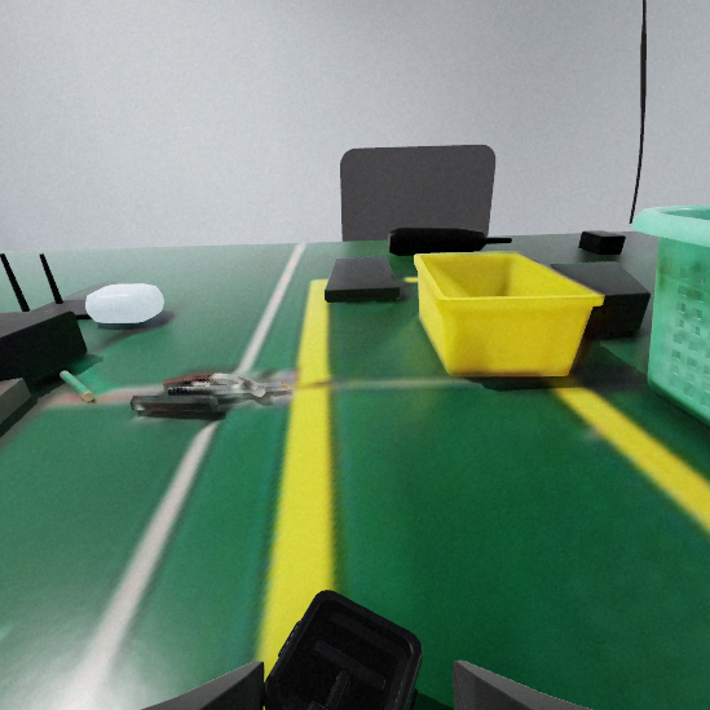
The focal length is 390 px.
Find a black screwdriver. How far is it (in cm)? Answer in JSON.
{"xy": [398, 246], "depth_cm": 60.9}
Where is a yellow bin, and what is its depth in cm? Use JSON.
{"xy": [528, 325], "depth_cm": 24.8}
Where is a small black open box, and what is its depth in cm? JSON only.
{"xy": [364, 678], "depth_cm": 9.0}
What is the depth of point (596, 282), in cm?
34.1
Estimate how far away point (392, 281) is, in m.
0.436
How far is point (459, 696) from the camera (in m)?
0.083
